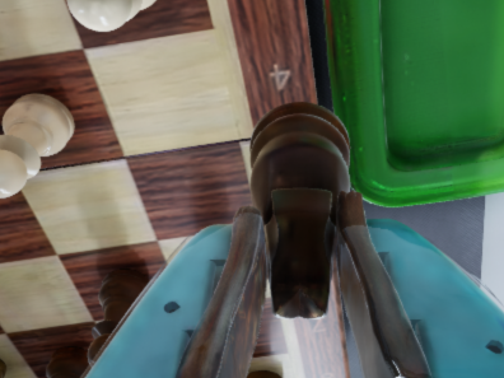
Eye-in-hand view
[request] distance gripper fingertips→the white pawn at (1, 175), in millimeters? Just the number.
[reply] 73
